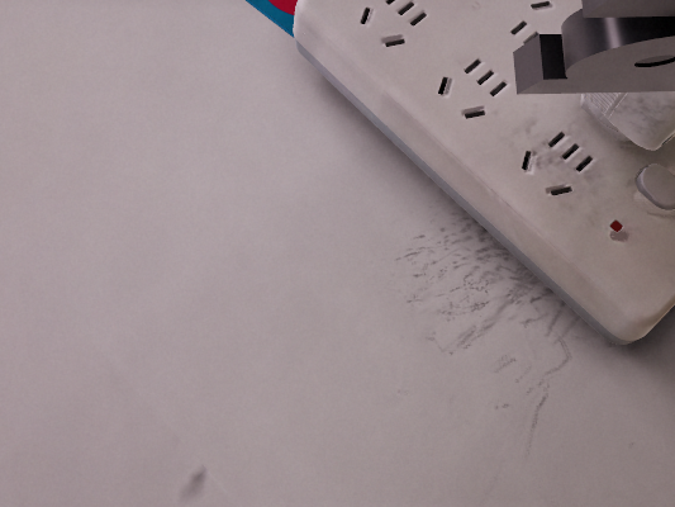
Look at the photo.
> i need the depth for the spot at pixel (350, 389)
12.1 inches
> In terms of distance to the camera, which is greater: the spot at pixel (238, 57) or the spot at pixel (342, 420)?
the spot at pixel (238, 57)
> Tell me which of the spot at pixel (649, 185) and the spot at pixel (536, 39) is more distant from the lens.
the spot at pixel (649, 185)
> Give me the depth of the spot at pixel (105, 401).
12.0 inches
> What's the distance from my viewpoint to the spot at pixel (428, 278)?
12.7 inches
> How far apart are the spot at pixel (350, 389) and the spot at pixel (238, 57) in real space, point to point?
5.9 inches
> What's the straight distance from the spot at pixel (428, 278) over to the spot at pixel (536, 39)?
10.3 inches
